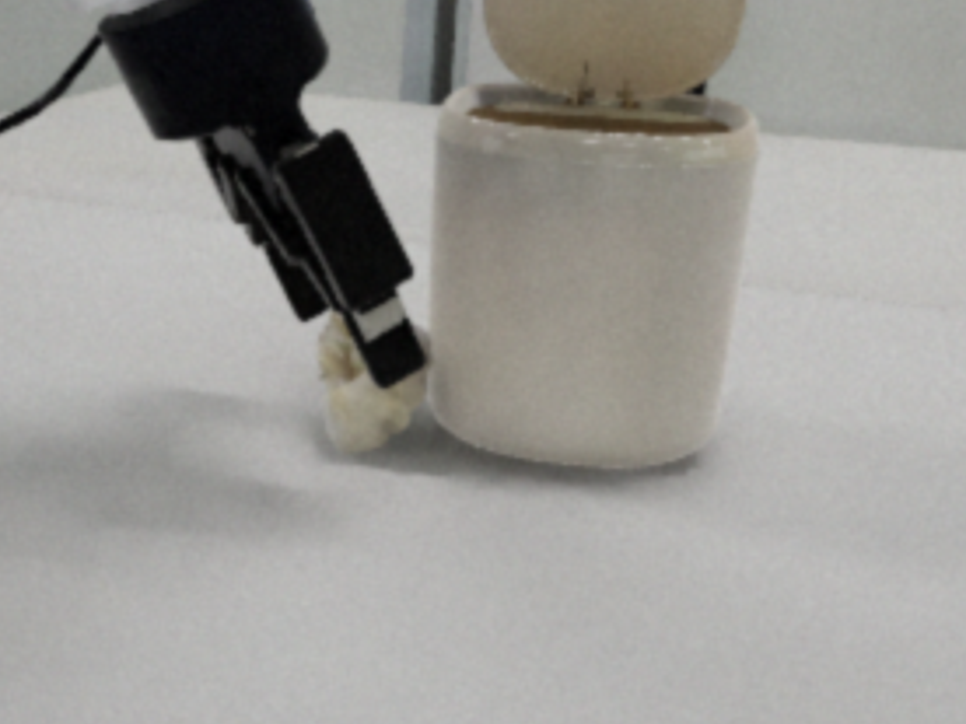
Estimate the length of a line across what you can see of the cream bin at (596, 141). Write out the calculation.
Real size ≈ 12.7 cm
Edge pixels: (434, 139), (759, 158)
Size in the image = sqrt((759 - 434)^2 + (158 - 139)^2) = 326 px
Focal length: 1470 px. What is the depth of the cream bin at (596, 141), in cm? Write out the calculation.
Distance = focal length * real size / size in the image = 1470 * 12.7 / 326 = 57.3 cm
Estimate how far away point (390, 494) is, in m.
0.572
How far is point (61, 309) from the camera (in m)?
0.788
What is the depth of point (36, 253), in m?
0.895
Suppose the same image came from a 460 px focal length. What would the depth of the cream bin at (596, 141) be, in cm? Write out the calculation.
Distance = focal length * real size / size in the image = 460 * 12.7 / 326 = 17.9 cm
